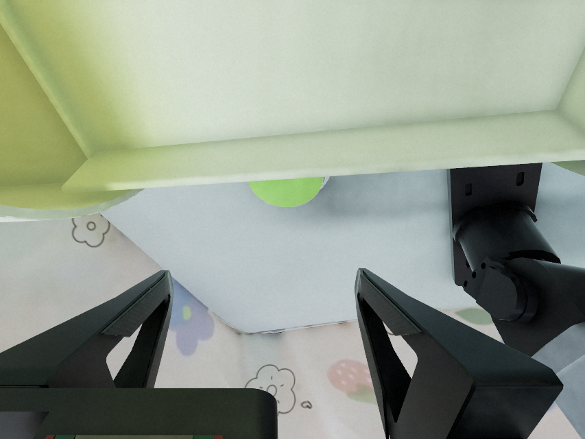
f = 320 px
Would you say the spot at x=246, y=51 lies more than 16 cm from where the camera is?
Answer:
No.
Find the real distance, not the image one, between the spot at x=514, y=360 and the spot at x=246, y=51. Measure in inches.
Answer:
3.8 in.
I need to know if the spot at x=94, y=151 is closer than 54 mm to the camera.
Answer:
No.
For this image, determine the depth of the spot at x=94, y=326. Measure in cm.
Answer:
8.8 cm.
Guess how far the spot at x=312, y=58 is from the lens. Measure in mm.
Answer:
75 mm.
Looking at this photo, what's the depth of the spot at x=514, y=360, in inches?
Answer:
3.1 in.
